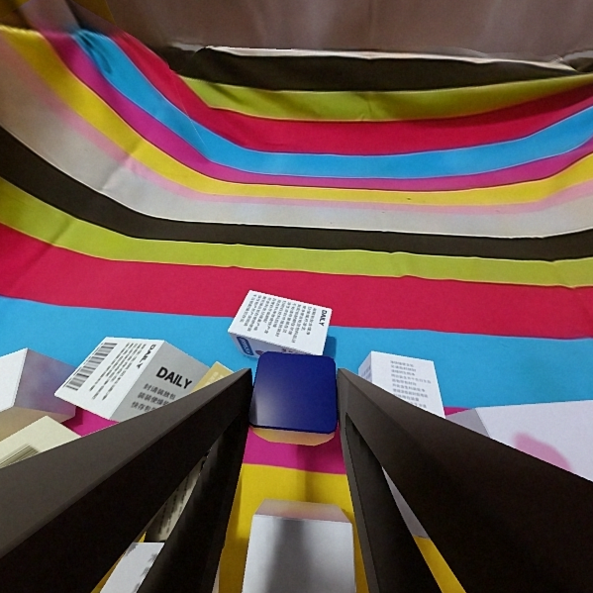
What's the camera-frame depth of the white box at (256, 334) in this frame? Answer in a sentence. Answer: The z-distance from the camera to the white box at (256, 334) is 14.1 centimeters.
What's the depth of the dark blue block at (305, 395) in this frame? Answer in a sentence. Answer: The z-distance from the camera to the dark blue block at (305, 395) is 6.2 centimeters.
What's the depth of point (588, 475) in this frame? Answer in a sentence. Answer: The z-distance from the camera to point (588, 475) is 9.6 centimeters.
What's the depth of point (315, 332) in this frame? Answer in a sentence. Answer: The z-distance from the camera to point (315, 332) is 14.2 centimeters.
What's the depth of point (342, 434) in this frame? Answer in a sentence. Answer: The z-distance from the camera to point (342, 434) is 5.9 centimeters.
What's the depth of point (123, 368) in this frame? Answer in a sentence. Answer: The z-distance from the camera to point (123, 368) is 11.0 centimeters.
